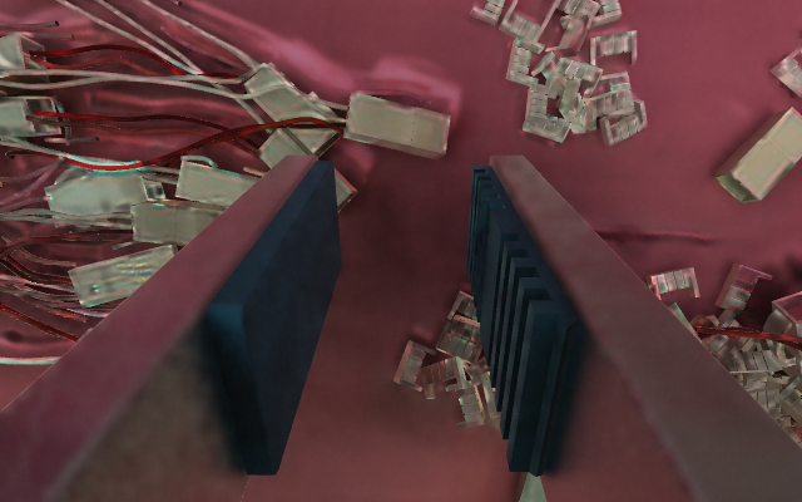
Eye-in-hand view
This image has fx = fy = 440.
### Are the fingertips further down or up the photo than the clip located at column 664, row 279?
In the photo, the fingertips appear further up.

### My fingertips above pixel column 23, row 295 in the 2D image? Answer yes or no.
Yes.

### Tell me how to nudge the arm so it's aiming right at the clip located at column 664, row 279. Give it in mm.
Adjust 70 millimeters to the right and 29 millimeters down.

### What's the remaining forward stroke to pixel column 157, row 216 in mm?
Pixel column 157, row 216: 30 millimeters.

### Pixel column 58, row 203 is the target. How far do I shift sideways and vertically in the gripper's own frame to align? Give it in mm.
To line the gripper up with pixel column 58, row 203 in its own frame, it should move 93 millimeters to the left and 10 millimeters down.

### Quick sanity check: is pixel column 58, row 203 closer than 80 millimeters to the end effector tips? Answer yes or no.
No

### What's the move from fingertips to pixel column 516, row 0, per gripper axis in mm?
The move is 29 millimeters to the right, 38 millimeters up and 62 millimeters forward.

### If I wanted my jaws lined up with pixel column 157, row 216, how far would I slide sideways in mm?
Something like 67 millimeters to the left.

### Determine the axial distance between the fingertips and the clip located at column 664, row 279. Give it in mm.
Estimated 28 millimeters.

